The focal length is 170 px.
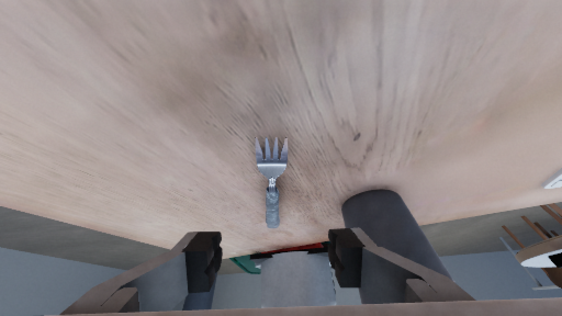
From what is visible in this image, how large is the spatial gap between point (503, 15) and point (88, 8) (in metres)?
0.181

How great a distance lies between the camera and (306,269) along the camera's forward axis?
0.330 m

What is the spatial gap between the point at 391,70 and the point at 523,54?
68 millimetres

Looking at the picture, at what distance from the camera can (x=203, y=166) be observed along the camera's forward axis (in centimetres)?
15.2

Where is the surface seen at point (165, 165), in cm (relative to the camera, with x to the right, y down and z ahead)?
(-9.9, 0.6, 14.9)

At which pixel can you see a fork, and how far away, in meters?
(272, 165), 0.150 meters

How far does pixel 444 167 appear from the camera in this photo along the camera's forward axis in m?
0.166

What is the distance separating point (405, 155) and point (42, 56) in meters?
0.238

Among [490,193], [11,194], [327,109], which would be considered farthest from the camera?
[490,193]

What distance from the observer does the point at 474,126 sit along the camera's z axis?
5.06 inches

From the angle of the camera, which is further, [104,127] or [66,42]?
[104,127]

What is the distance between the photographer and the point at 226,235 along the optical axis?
288mm

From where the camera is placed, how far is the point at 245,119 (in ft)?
0.381

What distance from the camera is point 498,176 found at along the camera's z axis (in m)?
0.181

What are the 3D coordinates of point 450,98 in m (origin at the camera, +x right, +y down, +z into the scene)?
(0.107, -0.038, 0.110)

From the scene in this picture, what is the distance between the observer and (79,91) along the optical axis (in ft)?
0.322

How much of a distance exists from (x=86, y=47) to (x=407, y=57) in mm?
159

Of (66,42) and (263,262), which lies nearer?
(66,42)
